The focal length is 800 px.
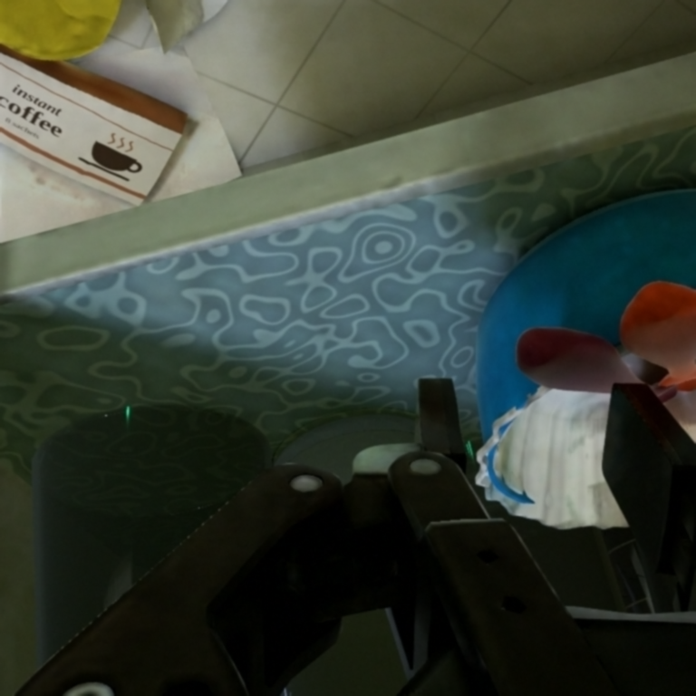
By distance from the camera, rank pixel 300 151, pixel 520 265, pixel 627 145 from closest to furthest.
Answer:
pixel 627 145 < pixel 520 265 < pixel 300 151

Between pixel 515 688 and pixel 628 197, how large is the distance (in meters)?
0.183

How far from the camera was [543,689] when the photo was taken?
2.96 inches

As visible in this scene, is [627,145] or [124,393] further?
[124,393]

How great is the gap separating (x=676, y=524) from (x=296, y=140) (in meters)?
0.566

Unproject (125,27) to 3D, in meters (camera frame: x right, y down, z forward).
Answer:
(-0.153, -0.220, 0.551)

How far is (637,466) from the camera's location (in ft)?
0.487

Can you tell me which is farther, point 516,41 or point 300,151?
point 300,151

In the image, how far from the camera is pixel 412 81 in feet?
2.057

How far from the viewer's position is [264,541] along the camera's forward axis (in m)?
0.105

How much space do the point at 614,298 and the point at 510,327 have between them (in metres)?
0.033

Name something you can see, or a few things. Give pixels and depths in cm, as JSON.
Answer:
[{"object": "purple spoon", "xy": [547, 349], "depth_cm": 16.1}]

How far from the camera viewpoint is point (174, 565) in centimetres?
10.0

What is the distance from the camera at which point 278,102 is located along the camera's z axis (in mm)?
622

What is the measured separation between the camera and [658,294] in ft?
0.513

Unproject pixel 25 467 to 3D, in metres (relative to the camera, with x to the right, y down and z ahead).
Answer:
(-0.119, 0.044, 0.295)

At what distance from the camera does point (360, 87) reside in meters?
0.623
